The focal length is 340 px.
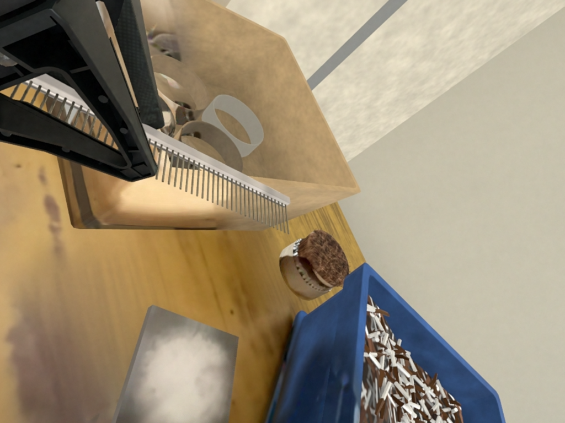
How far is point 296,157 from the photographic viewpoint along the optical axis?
470mm

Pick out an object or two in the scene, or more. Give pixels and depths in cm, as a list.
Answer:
- silver metal comb [274, 196]: 21.6 cm
- plastic ring [234, 155]: 43.6 cm

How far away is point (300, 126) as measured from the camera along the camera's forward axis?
46.6cm

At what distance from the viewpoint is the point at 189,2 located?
1.239 feet

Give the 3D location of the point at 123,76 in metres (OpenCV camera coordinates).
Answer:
(-0.052, -0.045, 0.113)

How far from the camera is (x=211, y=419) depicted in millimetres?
315

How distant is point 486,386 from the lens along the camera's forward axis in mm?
462

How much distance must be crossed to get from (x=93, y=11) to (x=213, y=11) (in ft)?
1.181

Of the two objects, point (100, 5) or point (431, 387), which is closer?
point (100, 5)

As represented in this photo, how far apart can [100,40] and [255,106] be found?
44.4 centimetres

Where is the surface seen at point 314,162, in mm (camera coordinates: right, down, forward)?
(42, -64, 451)

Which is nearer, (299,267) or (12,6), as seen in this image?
(12,6)

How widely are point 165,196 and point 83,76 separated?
178 mm

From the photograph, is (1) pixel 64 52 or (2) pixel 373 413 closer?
(1) pixel 64 52

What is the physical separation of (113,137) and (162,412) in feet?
0.858

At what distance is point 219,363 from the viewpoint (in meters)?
0.349

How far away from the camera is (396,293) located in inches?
16.41

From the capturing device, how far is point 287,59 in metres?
0.482
